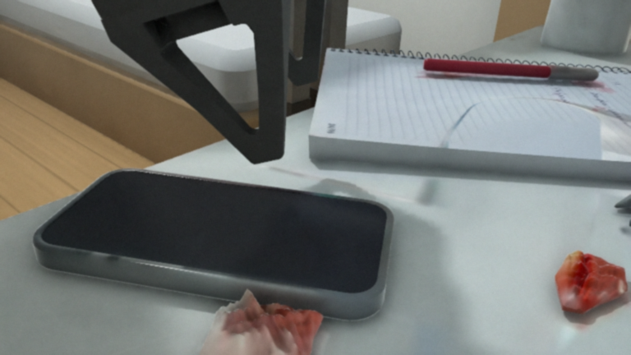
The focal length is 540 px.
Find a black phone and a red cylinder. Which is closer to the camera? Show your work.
Black phone: pixel (193, 218), depth ≈ 24.6 cm
Red cylinder: pixel (491, 70), depth ≈ 44.6 cm
Depths: 24.6 < 44.6
Closer to the camera: black phone
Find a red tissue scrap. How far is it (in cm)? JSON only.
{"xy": [578, 279], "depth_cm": 22.3}
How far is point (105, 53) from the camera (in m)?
2.00
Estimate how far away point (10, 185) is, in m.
1.83
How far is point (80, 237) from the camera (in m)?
0.23
